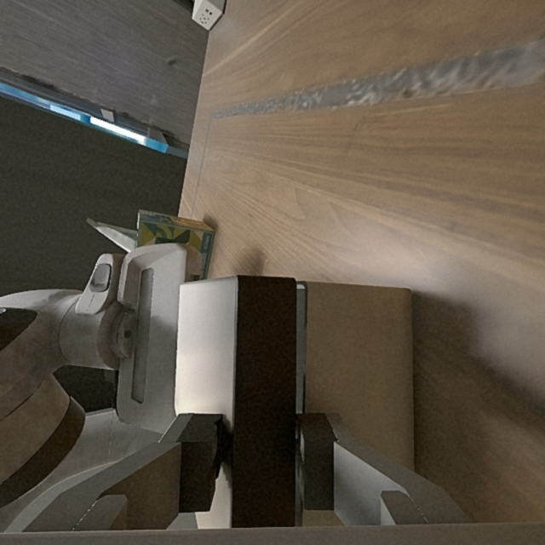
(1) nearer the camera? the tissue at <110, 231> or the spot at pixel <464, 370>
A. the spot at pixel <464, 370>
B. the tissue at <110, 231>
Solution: A.
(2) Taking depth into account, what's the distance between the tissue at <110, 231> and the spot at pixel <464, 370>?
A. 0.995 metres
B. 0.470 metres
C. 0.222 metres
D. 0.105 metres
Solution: B.
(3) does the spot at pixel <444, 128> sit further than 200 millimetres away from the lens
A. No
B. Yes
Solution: A.
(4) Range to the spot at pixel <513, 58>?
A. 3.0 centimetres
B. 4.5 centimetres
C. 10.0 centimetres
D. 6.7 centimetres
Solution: C.
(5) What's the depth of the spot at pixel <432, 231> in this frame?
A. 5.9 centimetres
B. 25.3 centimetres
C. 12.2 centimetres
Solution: C.
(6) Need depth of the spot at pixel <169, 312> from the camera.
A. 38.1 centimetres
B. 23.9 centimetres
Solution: B.
